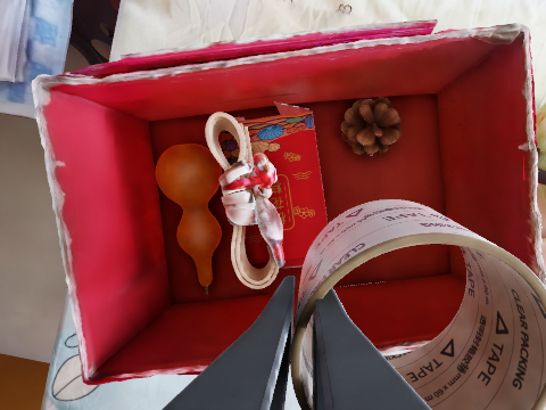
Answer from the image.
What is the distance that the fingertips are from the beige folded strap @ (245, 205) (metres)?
Approximately 0.110 m.
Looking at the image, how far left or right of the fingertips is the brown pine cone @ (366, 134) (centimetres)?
Around 4.5 cm to the right.
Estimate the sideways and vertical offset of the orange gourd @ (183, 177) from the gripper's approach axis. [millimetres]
The alignment correction needed for the orange gourd @ (183, 177) in the gripper's frame is 99 mm to the left and 20 mm down.
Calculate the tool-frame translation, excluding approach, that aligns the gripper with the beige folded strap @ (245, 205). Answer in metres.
You'd move 0.044 m to the left and 0.023 m down.
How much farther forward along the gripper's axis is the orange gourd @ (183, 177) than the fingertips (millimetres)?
Roughly 134 mm ahead of the tips.
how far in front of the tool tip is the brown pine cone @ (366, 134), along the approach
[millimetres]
I'd say 169 mm.
